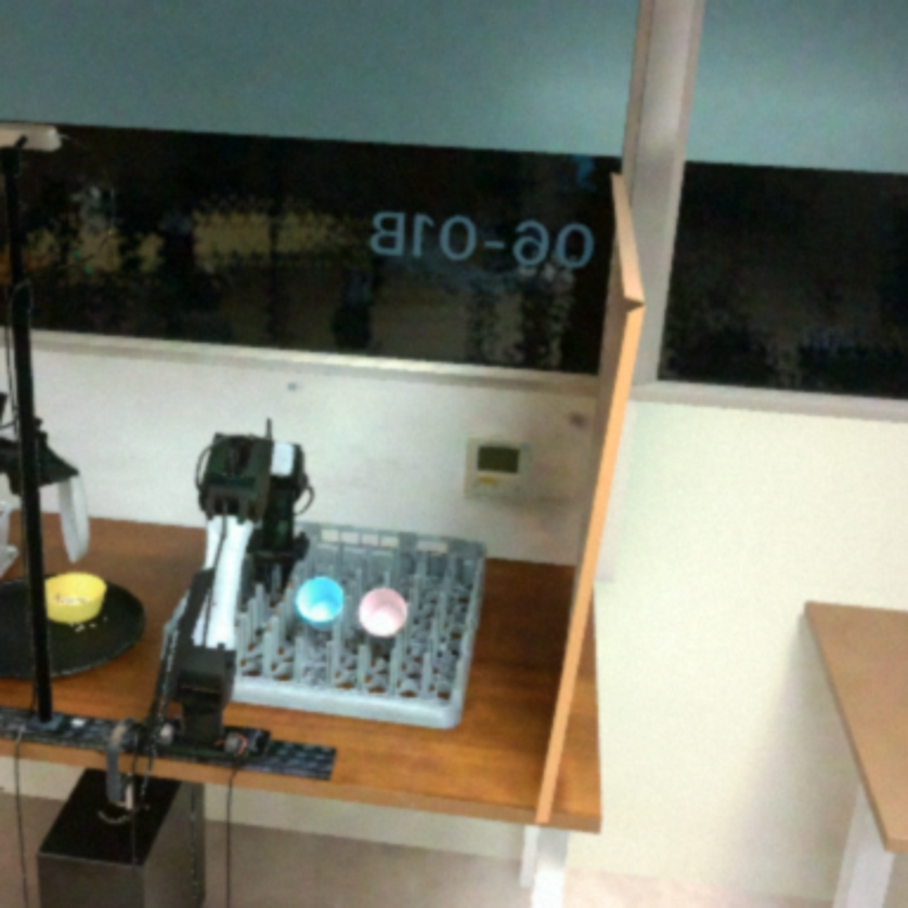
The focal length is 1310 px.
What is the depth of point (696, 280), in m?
2.429
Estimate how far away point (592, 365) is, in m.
2.519
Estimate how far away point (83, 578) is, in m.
2.408
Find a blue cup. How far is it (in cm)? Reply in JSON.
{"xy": [327, 594], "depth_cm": 220.8}
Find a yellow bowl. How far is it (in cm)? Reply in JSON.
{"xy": [91, 587], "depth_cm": 240.5}
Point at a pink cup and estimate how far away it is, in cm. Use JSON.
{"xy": [377, 620], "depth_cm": 220.4}
